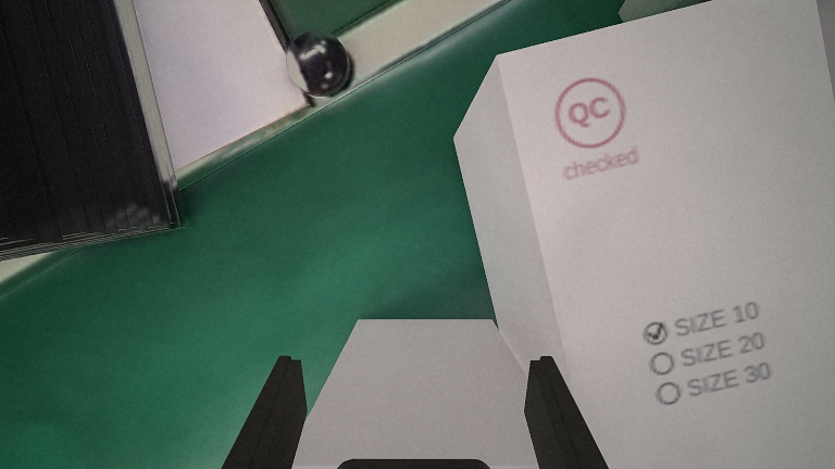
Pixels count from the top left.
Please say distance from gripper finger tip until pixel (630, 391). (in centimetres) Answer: approx. 8.1 centimetres
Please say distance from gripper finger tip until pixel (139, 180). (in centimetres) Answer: approx. 28.1 centimetres
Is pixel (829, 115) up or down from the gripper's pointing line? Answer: up
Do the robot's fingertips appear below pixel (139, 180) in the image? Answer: yes
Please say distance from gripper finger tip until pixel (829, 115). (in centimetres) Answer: approx. 17.1 centimetres
